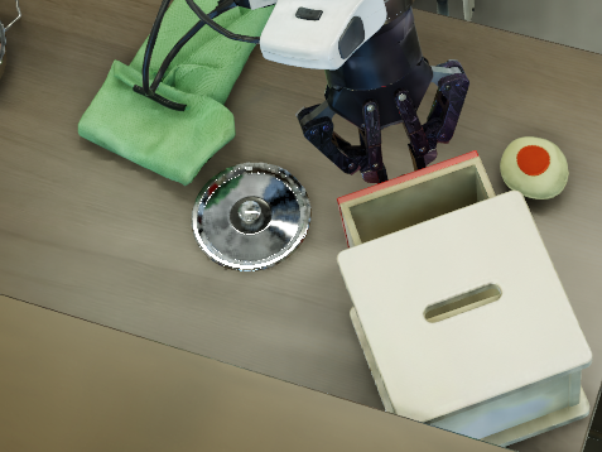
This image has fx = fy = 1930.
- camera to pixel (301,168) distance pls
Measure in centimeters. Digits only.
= 160
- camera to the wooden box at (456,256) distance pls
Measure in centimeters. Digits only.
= 143
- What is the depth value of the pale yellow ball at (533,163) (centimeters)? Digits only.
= 154
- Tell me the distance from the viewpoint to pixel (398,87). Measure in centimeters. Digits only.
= 147
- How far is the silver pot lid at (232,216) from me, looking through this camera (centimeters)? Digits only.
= 159
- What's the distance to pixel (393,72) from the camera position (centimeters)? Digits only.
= 143
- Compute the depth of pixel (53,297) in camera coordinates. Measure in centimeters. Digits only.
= 158
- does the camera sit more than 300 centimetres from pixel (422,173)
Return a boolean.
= False
